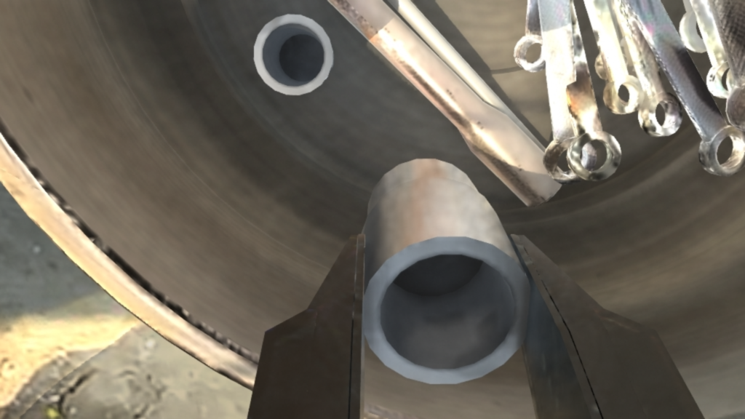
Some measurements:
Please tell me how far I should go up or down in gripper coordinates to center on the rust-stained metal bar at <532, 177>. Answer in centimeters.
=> down: 7.3
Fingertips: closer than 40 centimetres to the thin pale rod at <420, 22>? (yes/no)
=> Yes.
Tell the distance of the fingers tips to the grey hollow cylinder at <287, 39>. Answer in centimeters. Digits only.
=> 18.3
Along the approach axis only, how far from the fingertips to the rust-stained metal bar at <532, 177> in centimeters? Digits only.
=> 16.0
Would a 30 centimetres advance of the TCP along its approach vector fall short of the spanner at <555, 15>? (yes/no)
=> No.
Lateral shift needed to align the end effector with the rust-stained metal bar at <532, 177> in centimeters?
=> right: 6.1
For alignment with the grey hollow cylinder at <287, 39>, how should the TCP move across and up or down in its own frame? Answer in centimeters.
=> left: 4.8 / down: 1.5
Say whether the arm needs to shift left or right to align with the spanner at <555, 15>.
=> right
